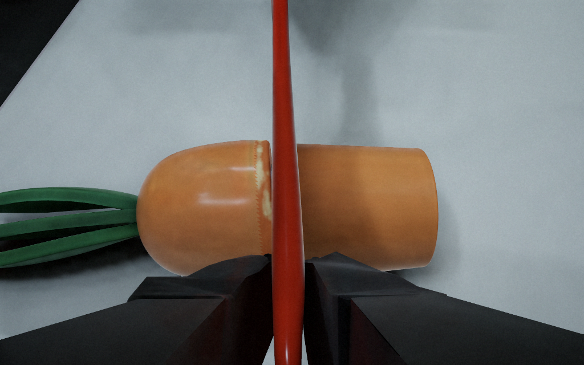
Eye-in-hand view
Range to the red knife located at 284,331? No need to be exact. ~6 centimeters
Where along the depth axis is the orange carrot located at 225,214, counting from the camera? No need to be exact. ~13 centimeters
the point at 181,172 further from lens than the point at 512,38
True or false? False
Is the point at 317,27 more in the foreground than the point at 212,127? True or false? False
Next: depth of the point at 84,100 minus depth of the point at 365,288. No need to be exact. ~14 centimeters
